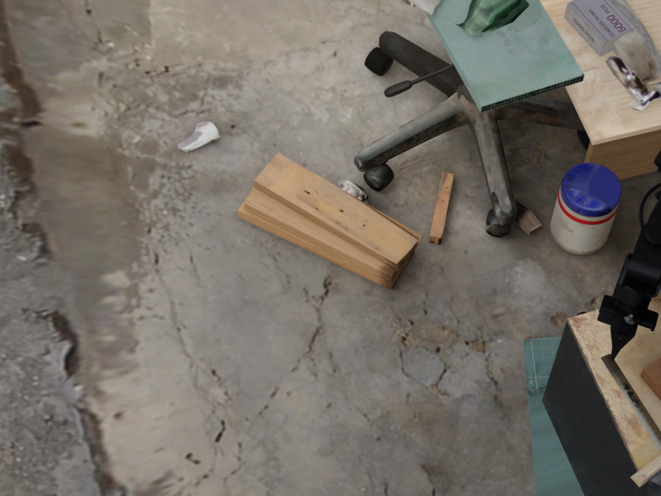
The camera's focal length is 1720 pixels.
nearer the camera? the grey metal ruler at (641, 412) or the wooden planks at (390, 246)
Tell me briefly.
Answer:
The grey metal ruler is nearer the lens.
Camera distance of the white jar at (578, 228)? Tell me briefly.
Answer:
Estimated at 3.59 m.
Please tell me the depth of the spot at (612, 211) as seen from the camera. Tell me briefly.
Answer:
That's 3.55 m.
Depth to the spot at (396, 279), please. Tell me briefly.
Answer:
Roughly 3.60 m.
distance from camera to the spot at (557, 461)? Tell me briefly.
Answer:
Close to 3.40 m.
